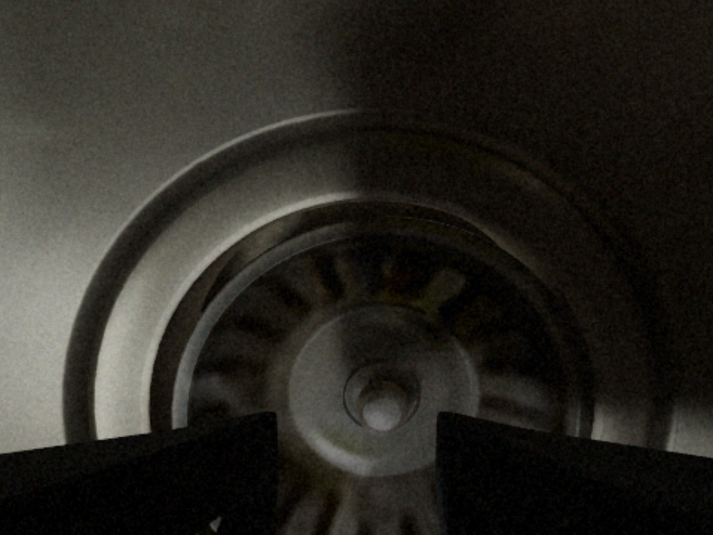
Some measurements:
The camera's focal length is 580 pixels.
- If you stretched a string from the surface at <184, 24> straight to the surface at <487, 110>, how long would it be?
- 5 centimeters
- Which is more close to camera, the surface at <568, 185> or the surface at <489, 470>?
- the surface at <489, 470>
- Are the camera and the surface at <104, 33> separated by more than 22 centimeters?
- no
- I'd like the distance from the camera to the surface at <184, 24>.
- 9 centimeters
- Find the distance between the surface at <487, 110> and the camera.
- 10 centimeters
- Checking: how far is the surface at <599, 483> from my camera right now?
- 4 centimeters
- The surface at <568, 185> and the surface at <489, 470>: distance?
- 6 centimeters
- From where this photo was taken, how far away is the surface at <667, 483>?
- 4 centimeters
